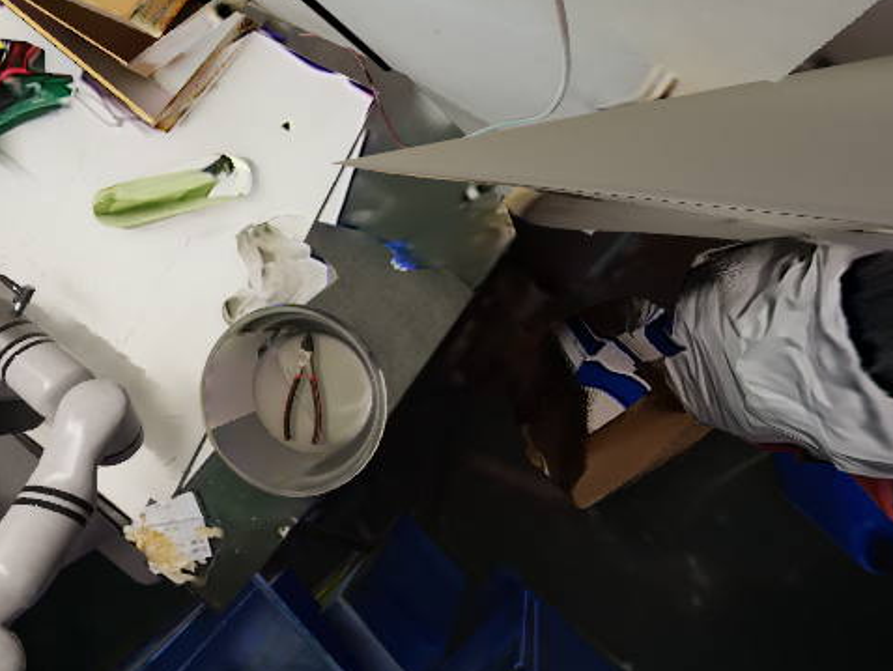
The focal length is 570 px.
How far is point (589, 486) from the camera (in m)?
1.070
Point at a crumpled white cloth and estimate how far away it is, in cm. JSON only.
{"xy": [284, 270], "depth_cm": 61.2}
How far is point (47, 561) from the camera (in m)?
0.461
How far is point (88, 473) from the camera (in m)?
0.498
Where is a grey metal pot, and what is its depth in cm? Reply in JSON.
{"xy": [296, 464], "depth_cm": 61.6}
